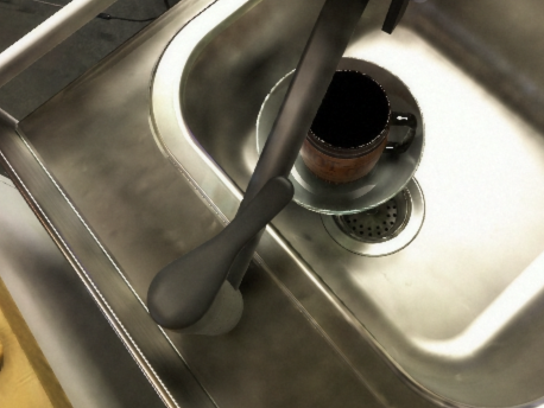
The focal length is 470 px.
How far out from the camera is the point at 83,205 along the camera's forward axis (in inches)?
16.09

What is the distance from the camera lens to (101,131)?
0.43 meters

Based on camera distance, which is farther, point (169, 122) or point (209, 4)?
point (209, 4)

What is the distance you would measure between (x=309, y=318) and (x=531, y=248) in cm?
28.4

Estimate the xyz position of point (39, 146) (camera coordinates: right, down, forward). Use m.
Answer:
(-0.212, -0.053, 0.429)

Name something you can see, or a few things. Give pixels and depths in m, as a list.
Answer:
- tap lever [166, 304]: 0.274 m
- cup [345, 134]: 0.549 m

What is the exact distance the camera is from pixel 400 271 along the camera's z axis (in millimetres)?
513

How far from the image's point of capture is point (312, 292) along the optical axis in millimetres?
366

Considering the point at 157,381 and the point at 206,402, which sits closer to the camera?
the point at 157,381

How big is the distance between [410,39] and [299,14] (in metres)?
0.16

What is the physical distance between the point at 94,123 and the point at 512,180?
44.1 centimetres

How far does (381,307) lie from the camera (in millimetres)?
501

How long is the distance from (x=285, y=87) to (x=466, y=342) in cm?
32.5

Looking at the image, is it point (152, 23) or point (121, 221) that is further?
point (152, 23)

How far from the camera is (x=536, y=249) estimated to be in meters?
0.50

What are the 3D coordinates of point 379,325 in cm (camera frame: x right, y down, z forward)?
(10.9, 12.4, 49.0)

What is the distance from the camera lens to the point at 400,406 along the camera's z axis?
1.111 feet

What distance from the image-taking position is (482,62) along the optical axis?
553 millimetres
